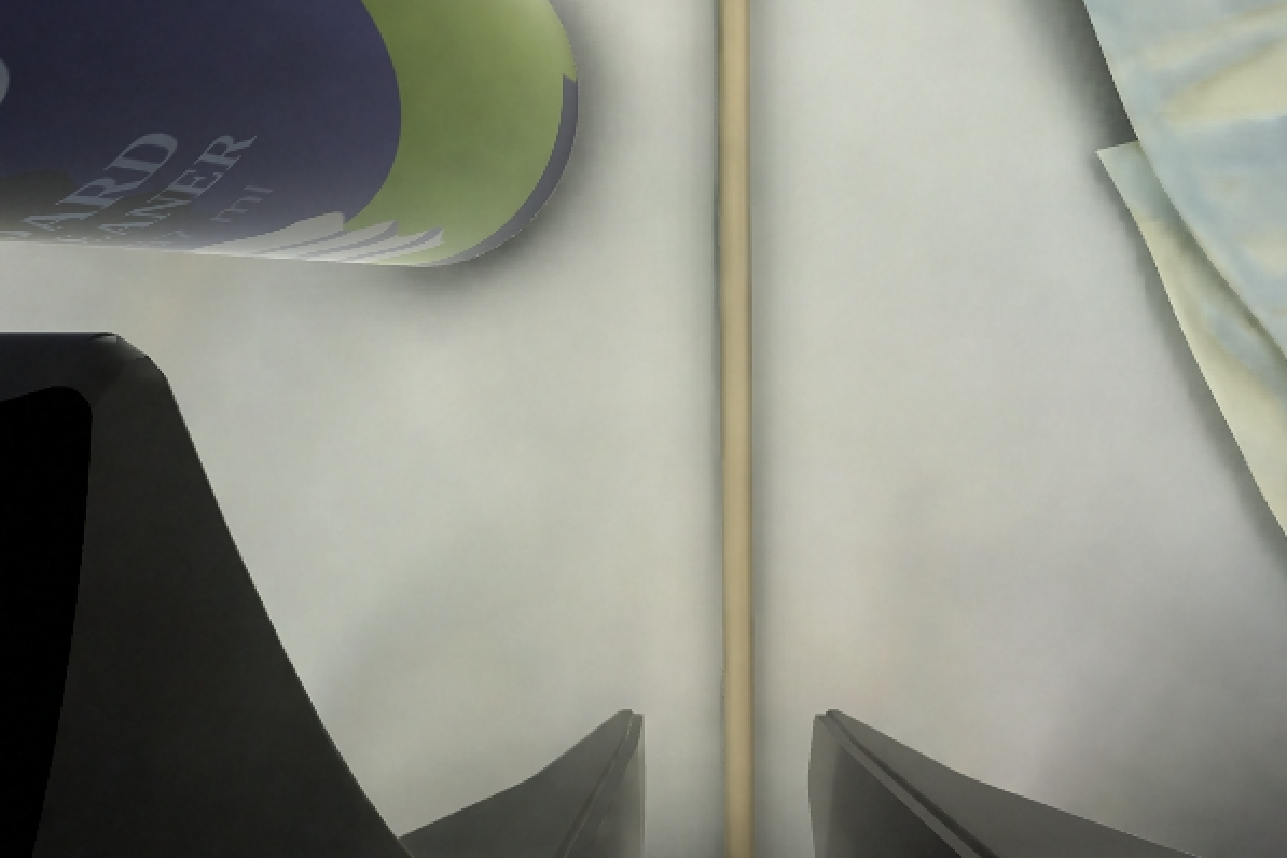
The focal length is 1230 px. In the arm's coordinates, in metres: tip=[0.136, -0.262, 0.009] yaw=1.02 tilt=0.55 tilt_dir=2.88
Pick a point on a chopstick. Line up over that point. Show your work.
Chopstick: at (734, 20)
Going straight down, the gripper lands at: (784, 585)
Gap right in the image: about -0.008 m
Gap up in the image: about 0.086 m
Image right, in the arm's axes = (cos(yaw), sin(yaw)) = (cos(1.02), sin(1.02)) = (0.523, 0.852)
Image up, in the arm's axes = (-sin(yaw), cos(yaw)) = (-0.852, 0.523)
Move = gap right * image right + gap up * image up = -0.008 * (0.523, 0.852) + 0.086 * (-0.852, 0.523) = (-0.077, 0.038) m
Goal = tip + move = (0.136, -0.262) + (-0.077, 0.038) = (0.059, -0.224) m
Distance to move = sqrt((-0.077)^2 + 0.038^2) = 0.086 m
Lined up before moving (within 0.02 m)? 0.086 >= 0.02, so no
